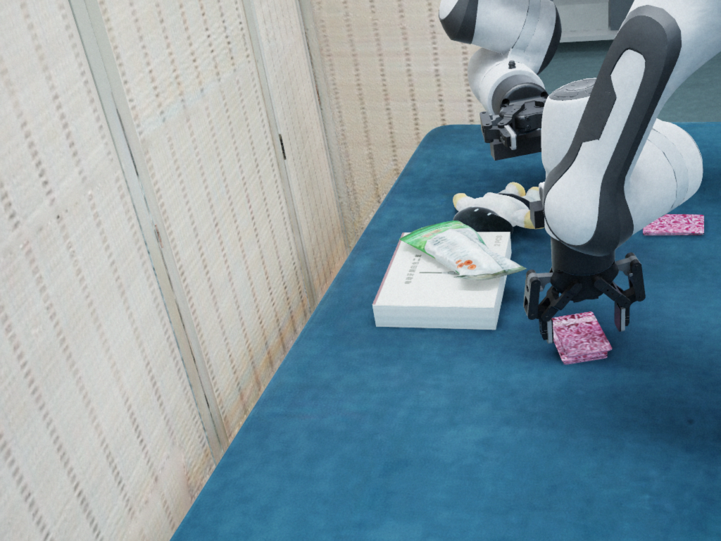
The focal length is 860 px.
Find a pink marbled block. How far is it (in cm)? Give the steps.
Position in the image: (572, 332)
Opposite edges: (558, 338), (602, 330)
Apparent size = √((602 − 558)² + (338 − 330)²) = 45 px
Real size ≈ 5.9 cm
Depth = focal length × real size ÷ apparent size = 860 × 5.9 ÷ 45 = 112.8 cm
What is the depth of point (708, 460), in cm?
93.3
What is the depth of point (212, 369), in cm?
122.9
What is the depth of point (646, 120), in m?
0.759
